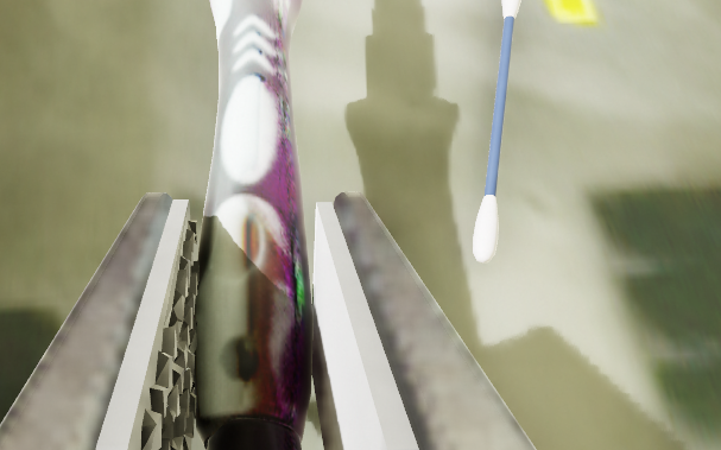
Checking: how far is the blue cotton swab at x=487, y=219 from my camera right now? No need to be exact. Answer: around 5 in
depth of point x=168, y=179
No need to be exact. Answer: around 5 in
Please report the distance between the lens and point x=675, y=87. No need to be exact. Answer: around 7 in
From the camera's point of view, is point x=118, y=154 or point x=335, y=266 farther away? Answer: point x=118, y=154
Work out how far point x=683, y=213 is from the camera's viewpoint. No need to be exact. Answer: around 6 in
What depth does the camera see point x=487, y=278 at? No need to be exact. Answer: around 5 in
